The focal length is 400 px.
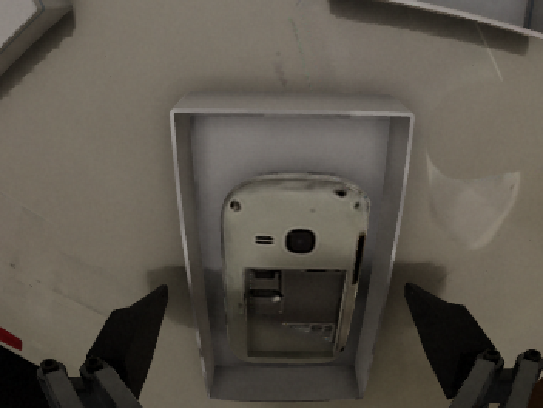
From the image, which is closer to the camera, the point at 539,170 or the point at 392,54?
the point at 392,54

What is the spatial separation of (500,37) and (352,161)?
0.084 m

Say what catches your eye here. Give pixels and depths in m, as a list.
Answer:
- white phone (283, 314): 0.184 m

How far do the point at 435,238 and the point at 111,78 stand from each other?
16.5 centimetres

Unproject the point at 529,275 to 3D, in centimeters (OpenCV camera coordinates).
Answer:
(15.0, 4.7, 20.2)

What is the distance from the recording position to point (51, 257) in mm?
196

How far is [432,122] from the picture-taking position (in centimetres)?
15.9

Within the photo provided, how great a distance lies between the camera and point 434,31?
0.461 feet

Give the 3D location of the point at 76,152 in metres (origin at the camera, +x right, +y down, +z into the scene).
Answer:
(-0.088, -0.021, 0.166)

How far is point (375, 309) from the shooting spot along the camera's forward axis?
18.2cm

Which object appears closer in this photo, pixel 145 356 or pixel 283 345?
pixel 145 356

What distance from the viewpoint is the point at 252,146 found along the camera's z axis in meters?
0.162

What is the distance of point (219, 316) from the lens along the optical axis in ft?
0.678

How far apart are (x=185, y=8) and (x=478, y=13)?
11.8 centimetres

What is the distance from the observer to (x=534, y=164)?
168 mm

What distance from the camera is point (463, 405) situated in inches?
3.11

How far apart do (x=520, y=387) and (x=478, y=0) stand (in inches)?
5.48

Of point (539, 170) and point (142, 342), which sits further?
point (539, 170)
